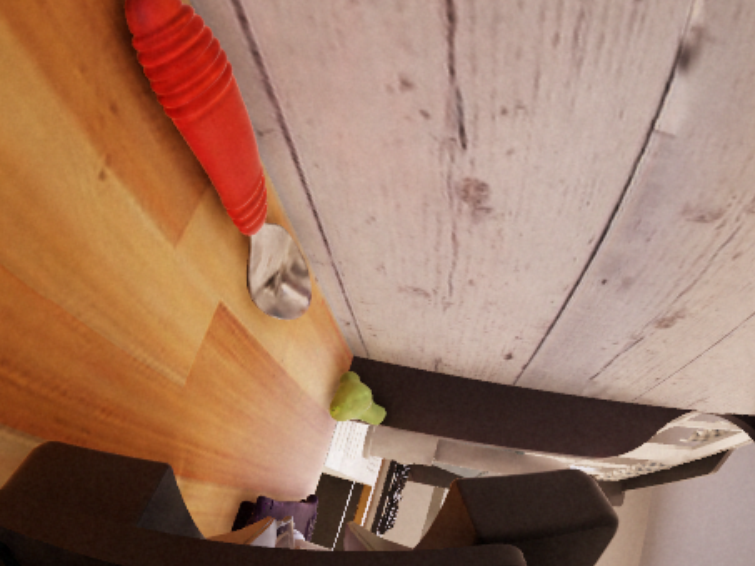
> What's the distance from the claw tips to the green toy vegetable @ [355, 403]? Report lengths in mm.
128 mm
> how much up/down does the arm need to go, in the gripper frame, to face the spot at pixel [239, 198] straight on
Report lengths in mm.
114 mm up
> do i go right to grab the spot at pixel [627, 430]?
yes
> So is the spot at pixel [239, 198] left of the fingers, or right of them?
left
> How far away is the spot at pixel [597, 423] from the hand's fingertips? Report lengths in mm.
226 mm
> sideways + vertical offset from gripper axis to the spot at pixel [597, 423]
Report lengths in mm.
194 mm right, 46 mm down
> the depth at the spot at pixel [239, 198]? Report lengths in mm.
120 mm
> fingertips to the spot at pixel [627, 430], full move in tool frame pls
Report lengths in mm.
217 mm right, 49 mm down, 96 mm forward
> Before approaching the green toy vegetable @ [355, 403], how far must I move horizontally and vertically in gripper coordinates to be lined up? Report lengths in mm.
23 mm right, 27 mm down
